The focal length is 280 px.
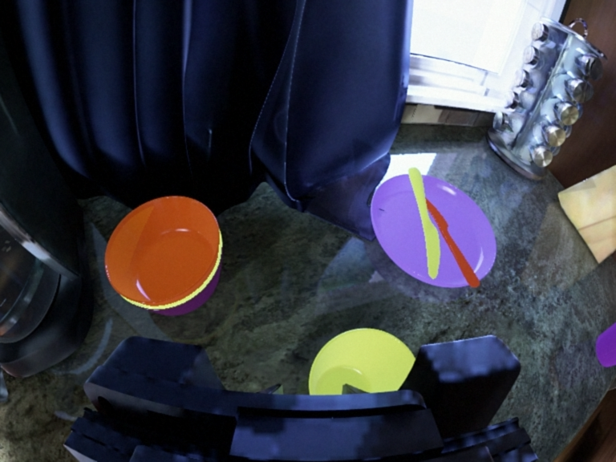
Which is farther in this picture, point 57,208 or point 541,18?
point 541,18

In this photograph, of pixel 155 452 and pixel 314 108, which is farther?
pixel 314 108

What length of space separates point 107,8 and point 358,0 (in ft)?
0.896

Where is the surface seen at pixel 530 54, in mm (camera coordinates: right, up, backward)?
(427, 338, -341)

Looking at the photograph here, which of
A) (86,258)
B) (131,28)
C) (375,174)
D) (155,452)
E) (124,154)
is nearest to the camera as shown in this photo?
(155,452)

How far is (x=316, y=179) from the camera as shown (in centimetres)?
34.2

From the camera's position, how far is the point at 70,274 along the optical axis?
0.222 meters

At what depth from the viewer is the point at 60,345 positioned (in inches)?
7.76

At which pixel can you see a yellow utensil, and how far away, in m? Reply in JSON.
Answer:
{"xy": [433, 259], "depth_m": 0.318}

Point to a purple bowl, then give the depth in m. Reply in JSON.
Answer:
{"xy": [209, 290], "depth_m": 0.250}

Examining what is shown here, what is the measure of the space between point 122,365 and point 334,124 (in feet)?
1.023

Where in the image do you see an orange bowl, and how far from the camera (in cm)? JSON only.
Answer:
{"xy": [169, 234], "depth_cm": 29.2}

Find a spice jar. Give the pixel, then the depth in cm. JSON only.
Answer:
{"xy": [509, 99], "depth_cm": 43.2}

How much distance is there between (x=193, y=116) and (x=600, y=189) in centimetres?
72.5

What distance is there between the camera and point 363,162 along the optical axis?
381 mm

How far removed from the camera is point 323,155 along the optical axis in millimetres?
327

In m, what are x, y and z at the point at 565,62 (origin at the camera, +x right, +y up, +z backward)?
(0.480, 0.313, -0.294)

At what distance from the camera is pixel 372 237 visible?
1.106 feet

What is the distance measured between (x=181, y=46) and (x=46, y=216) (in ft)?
0.744

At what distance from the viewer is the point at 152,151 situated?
345mm

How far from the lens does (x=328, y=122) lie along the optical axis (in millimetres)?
303
